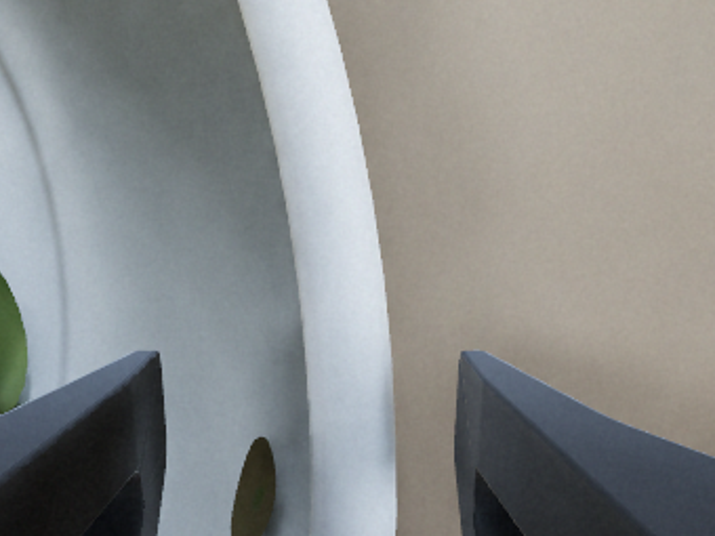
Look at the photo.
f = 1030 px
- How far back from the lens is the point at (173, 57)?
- 5.8 in
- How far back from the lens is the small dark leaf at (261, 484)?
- 5.7 in
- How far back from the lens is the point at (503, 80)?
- 5.2 in
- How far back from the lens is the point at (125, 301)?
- 6.1 in
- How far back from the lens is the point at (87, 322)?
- 6.3 in
